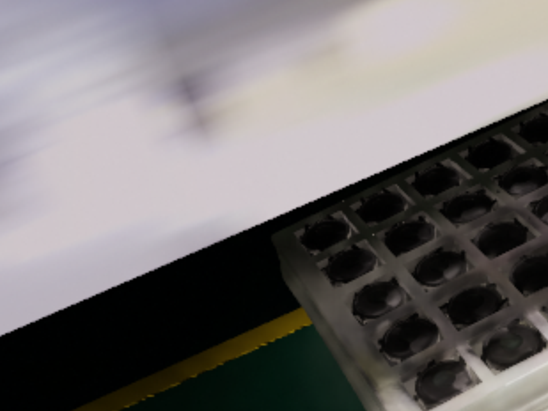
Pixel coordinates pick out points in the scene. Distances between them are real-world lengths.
The spot at pixel (410, 348) and the spot at pixel (543, 130) sit about 13 inches from each other.
The camera sees the spot at pixel (410, 348) at a depth of 36 inches.
Relative to the camera, the spot at pixel (350, 403) sits at a depth of 41 inches.
In camera coordinates, the spot at pixel (410, 202) has a depth of 43 inches.
The distance between the lens and the spot at pixel (265, 305) is 47 inches.
Measured from the camera, the spot at pixel (453, 206) is 41 inches away.
